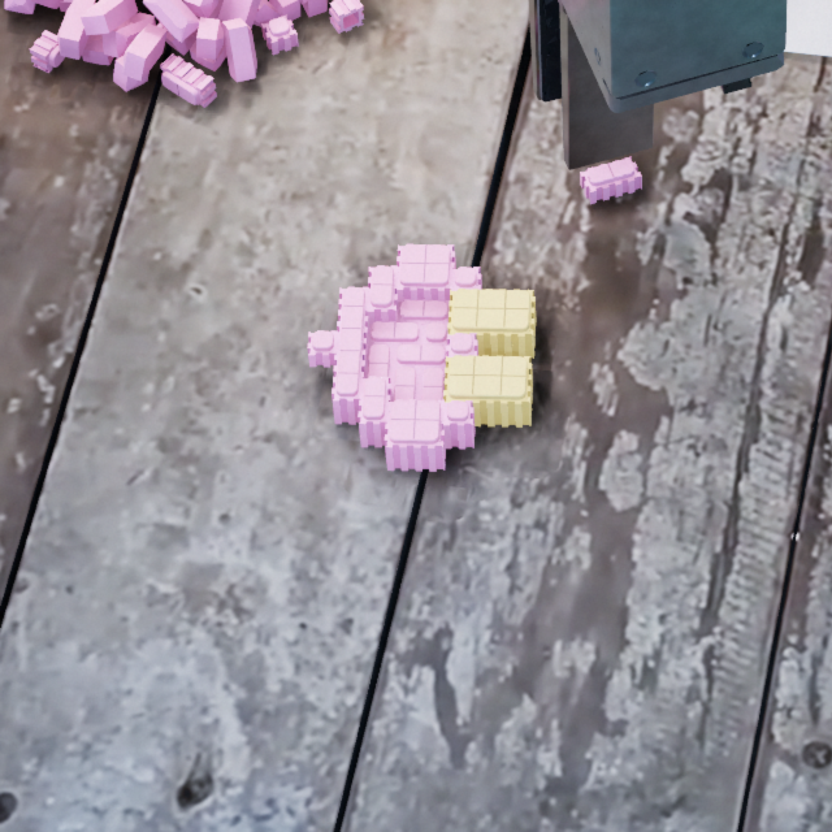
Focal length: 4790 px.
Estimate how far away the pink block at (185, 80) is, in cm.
129.3
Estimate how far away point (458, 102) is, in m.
1.302
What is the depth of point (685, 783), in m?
1.176
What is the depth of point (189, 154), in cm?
129.2
